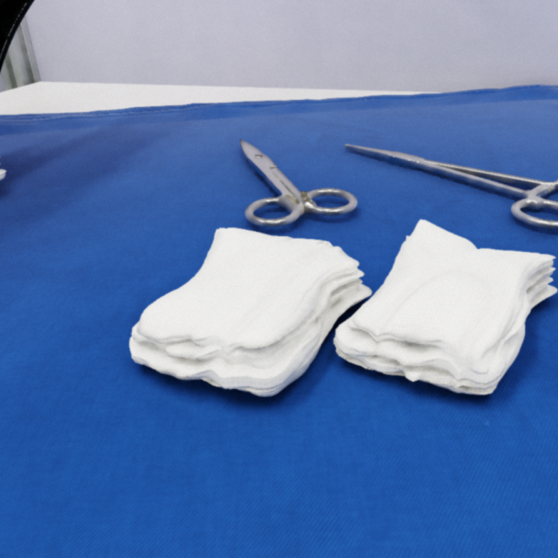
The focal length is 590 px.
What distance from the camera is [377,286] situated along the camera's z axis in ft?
0.729

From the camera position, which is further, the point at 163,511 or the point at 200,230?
the point at 200,230

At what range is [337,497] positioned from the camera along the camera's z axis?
139 mm

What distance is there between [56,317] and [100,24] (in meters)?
0.534

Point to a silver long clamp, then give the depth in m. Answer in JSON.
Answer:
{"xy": [533, 195], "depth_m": 0.275}

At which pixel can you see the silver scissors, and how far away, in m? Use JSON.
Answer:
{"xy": [302, 204], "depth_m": 0.278}

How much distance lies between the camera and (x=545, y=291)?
199mm

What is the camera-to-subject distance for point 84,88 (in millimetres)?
626

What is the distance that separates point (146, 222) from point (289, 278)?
0.405 ft

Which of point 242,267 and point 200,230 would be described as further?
point 200,230

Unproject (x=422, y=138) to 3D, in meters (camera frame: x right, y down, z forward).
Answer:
(0.095, -0.094, 0.387)

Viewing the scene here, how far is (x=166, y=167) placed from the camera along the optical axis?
0.364 m

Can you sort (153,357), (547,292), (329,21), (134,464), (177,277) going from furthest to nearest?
1. (329,21)
2. (177,277)
3. (547,292)
4. (153,357)
5. (134,464)

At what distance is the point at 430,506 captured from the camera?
0.443 ft

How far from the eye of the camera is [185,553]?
0.130 meters

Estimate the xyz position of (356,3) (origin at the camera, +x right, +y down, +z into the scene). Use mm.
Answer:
(72, -255, 535)

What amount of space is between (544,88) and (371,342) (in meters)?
0.402

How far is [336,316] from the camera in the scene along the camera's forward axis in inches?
7.67

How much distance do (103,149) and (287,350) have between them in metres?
0.293
